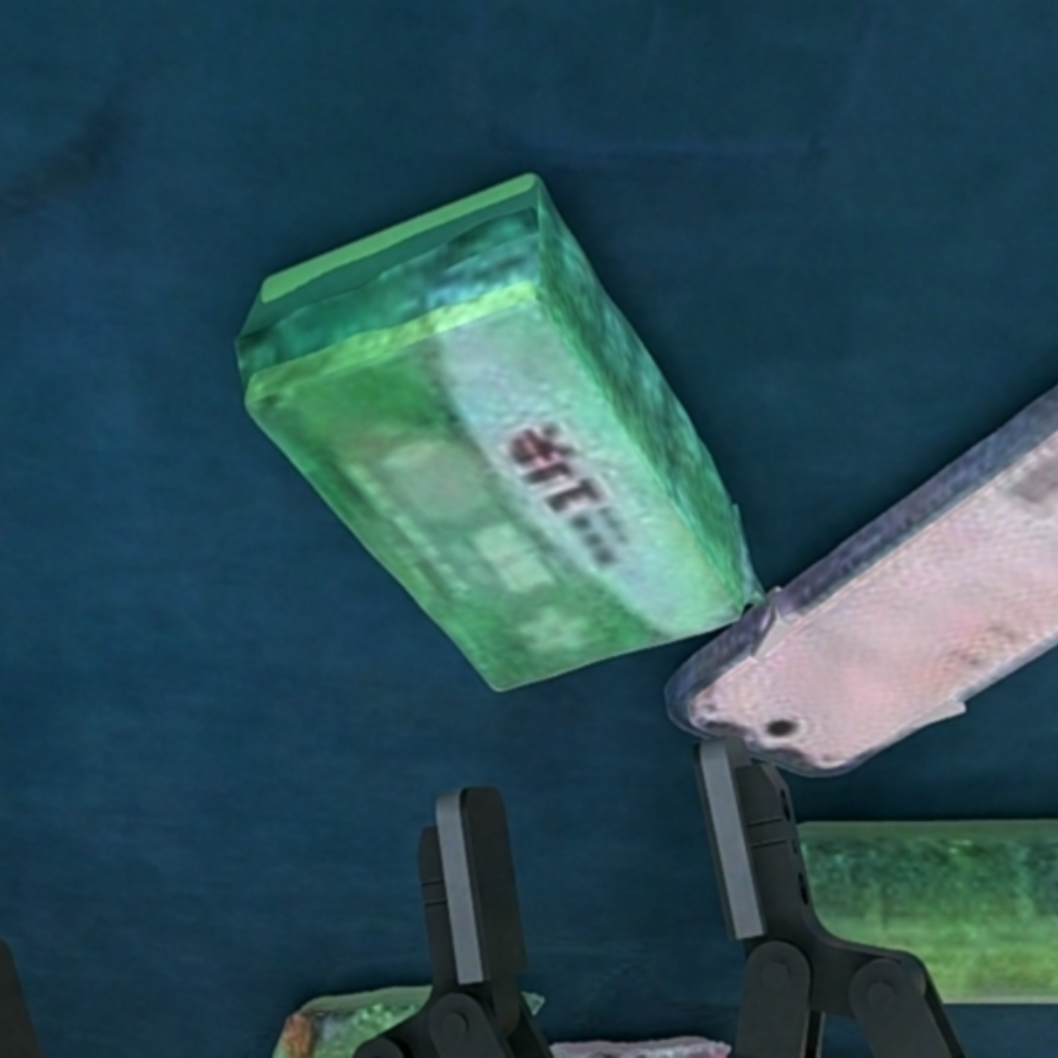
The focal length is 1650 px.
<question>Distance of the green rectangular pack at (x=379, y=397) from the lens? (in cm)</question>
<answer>32.6cm</answer>
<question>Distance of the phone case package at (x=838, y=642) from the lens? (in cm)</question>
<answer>42.9cm</answer>
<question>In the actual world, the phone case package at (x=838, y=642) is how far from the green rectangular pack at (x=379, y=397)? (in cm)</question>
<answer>16.0cm</answer>
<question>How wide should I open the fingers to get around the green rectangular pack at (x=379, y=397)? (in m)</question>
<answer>0.075m</answer>
